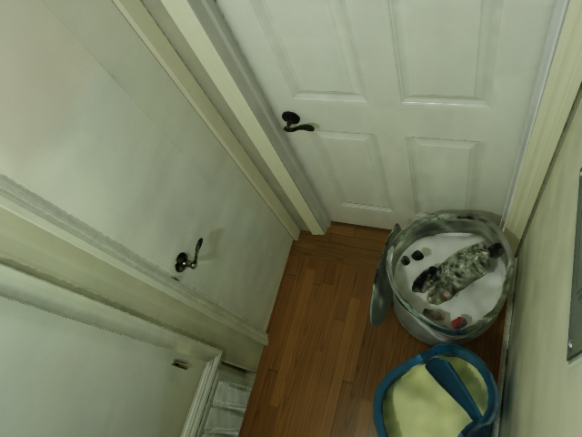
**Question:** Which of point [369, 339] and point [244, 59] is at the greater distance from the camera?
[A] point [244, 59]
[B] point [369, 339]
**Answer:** [B]

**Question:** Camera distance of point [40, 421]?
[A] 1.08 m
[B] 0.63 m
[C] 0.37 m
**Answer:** [A]

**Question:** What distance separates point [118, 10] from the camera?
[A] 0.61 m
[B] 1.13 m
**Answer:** [B]

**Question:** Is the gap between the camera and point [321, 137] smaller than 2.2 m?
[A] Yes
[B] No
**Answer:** [A]

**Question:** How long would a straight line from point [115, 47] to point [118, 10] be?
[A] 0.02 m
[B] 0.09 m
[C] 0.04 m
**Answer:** [B]

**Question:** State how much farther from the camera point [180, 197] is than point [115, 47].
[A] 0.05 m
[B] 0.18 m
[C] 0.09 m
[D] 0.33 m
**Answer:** [D]

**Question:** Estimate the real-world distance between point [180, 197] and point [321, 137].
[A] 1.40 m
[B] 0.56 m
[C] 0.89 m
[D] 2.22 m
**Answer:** [B]

